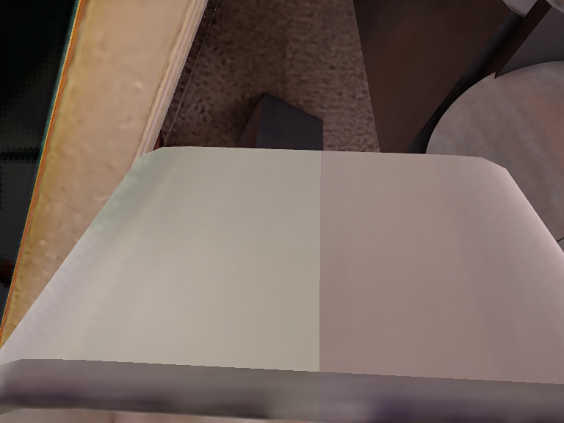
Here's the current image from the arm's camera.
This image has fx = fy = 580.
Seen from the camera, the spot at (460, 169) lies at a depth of 8.2 cm.
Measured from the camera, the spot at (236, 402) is 4.9 cm away.
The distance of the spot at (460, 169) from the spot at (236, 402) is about 4.9 cm.
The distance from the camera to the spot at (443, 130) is 38.0 cm.
